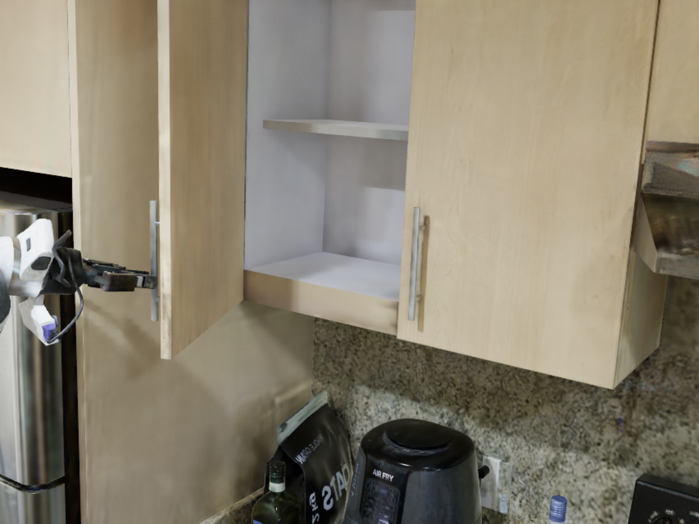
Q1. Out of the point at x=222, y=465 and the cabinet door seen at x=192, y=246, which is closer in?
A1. cabinet door seen at x=192, y=246

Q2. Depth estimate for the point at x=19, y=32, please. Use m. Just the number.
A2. 1.41

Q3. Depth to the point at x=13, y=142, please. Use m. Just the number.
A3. 1.46

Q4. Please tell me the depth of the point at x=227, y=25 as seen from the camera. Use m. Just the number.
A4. 1.50

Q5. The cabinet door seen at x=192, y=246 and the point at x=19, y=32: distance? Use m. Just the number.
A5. 0.47

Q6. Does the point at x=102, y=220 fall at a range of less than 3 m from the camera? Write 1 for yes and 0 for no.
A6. 1

